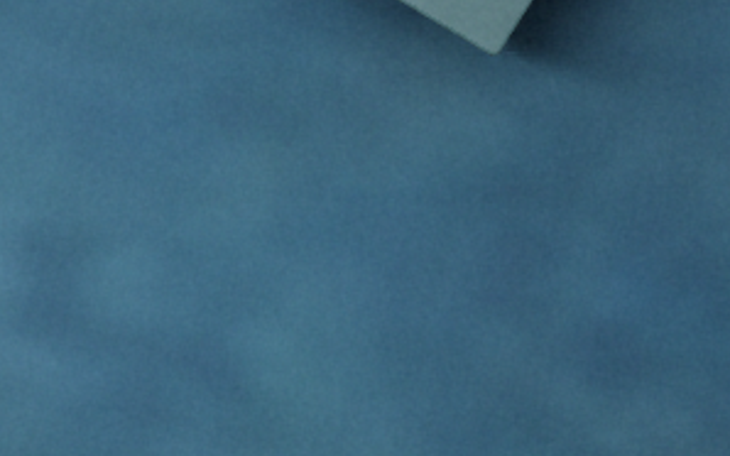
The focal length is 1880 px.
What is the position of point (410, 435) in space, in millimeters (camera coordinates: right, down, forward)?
(5, 23, 210)

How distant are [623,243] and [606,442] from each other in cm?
2.2

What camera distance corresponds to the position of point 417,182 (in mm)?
206

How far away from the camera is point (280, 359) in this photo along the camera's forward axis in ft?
0.689

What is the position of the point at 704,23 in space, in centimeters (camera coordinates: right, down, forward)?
(3.6, -2.2, 20.1)

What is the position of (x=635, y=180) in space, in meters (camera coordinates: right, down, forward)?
(0.029, -0.005, 0.204)

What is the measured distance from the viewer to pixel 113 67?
0.206 metres

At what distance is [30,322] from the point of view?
8.32 inches

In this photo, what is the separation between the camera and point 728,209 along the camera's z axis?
20.4 centimetres

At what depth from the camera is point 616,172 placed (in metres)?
0.204

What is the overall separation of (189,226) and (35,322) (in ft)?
0.068

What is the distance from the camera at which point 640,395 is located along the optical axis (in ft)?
0.682

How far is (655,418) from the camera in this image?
0.683 ft

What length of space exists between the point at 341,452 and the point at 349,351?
0.038 feet

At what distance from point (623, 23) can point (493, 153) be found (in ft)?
0.065

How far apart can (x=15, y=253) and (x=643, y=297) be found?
7.0cm

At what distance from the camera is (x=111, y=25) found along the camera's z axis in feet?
0.674
